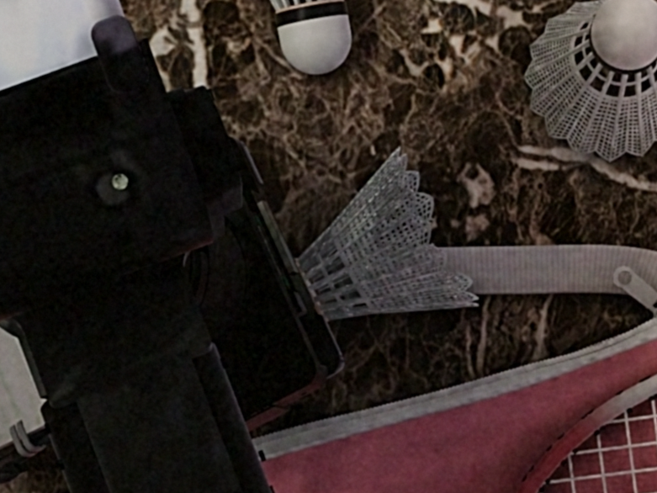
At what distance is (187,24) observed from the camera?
110.8 centimetres

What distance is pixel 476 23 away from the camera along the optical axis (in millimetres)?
1111

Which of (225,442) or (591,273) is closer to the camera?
(225,442)

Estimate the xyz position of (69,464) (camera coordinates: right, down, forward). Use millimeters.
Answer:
(-77, 65, 881)

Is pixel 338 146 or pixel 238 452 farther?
pixel 338 146

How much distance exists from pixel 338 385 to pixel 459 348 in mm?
47

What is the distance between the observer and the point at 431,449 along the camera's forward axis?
1.041 m

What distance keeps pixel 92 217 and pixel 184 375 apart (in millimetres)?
68

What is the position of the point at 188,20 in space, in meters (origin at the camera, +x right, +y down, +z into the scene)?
(-0.052, -0.085, 1.108)

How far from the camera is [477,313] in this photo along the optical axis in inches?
42.76

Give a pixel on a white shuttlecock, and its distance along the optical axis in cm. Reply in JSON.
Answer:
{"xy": [308, 267], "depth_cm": 107.7}

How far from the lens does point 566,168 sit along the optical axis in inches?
43.27

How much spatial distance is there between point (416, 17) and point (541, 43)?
0.049 meters

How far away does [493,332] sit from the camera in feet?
3.558

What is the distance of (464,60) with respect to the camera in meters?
1.107

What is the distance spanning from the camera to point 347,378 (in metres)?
1.080

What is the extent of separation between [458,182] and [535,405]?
99 mm
